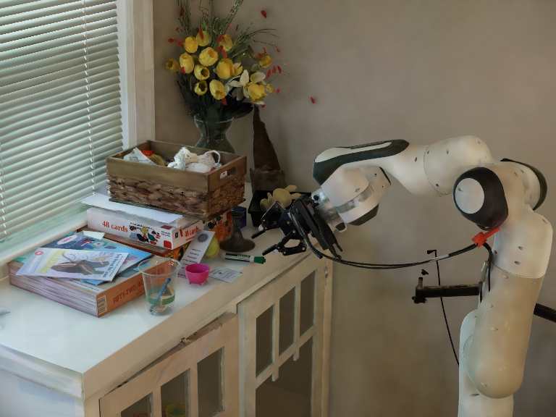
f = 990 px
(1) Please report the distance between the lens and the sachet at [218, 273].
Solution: Seen from the camera, the sachet at [218, 273] lies at a depth of 239 centimetres.
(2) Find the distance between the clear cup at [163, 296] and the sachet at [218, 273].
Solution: Going straight from the clear cup at [163, 296] to the sachet at [218, 273] covers 26 centimetres.
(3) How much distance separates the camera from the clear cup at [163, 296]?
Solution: The clear cup at [163, 296] lies at roughly 216 centimetres from the camera.
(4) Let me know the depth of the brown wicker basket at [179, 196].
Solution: The scene depth at the brown wicker basket at [179, 196] is 240 centimetres.
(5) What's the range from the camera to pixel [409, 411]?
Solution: Pixel [409, 411] appears at a camera distance of 296 centimetres.
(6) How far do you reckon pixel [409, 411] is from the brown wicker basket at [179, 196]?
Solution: distance from pixel [409, 411] to the brown wicker basket at [179, 196] is roughly 106 centimetres
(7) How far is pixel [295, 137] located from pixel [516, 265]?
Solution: A string stretched from pixel [295, 137] to pixel [516, 265] would measure 113 centimetres.
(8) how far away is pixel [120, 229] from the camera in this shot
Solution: From where the picture was taken, pixel [120, 229] is about 246 centimetres away.
